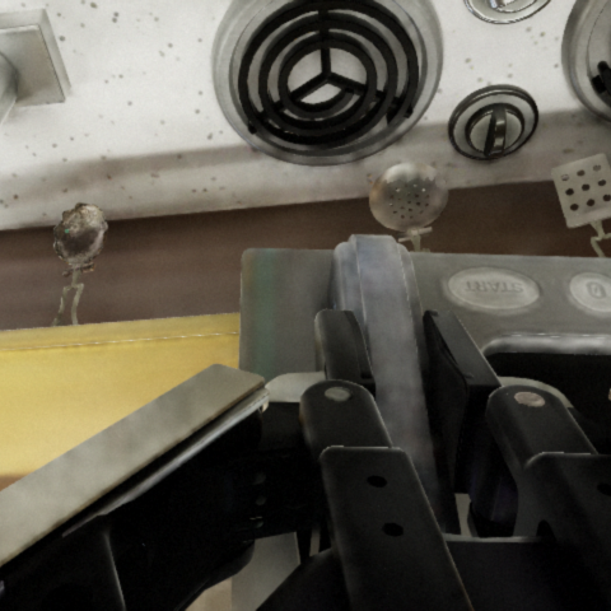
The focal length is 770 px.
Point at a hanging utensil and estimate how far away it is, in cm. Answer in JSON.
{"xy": [427, 173], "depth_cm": 43.7}
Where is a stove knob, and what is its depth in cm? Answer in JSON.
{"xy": [494, 135], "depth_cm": 46.4}
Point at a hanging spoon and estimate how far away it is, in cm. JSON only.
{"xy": [80, 232], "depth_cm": 46.7}
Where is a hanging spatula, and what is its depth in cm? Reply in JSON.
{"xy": [582, 164], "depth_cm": 42.5}
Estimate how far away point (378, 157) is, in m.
0.503
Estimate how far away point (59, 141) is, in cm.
50.1
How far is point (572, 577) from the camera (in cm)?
8.8
